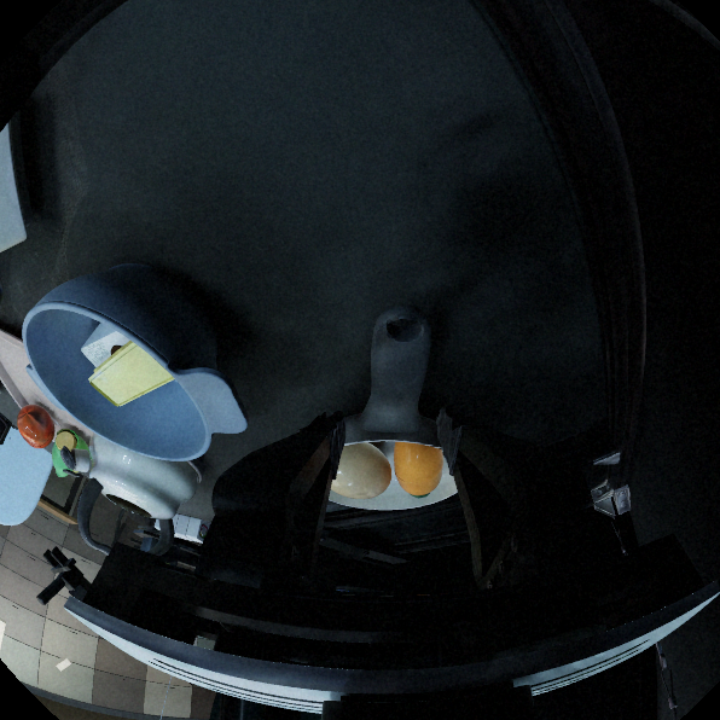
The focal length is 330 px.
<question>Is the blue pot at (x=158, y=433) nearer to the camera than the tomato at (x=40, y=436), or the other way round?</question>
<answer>The blue pot</answer>
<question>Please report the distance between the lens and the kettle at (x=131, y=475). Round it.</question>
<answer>0.22 m</answer>
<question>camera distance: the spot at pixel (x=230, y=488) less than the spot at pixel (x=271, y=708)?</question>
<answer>Yes</answer>
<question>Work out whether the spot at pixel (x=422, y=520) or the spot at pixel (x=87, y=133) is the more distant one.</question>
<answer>The spot at pixel (x=422, y=520)</answer>
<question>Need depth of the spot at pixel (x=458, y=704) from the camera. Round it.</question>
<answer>0.02 m</answer>
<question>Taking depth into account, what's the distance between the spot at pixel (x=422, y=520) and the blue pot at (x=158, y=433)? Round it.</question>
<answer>0.33 m</answer>
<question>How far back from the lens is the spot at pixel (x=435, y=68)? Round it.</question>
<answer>0.08 m</answer>
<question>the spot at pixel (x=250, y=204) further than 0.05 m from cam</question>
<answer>Yes</answer>
